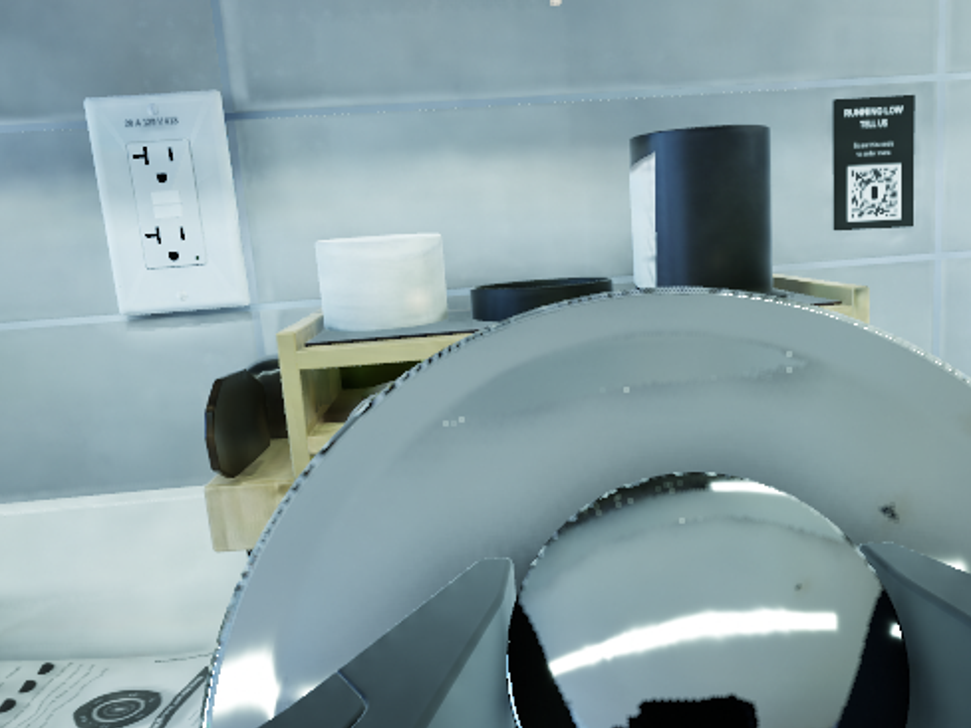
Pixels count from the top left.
In the gripper's forward direction, the gap from the tips to the small white jar measures 0.324 m.
The lateral shift required before the jaws line up with the small white jar is 0.087 m to the left.
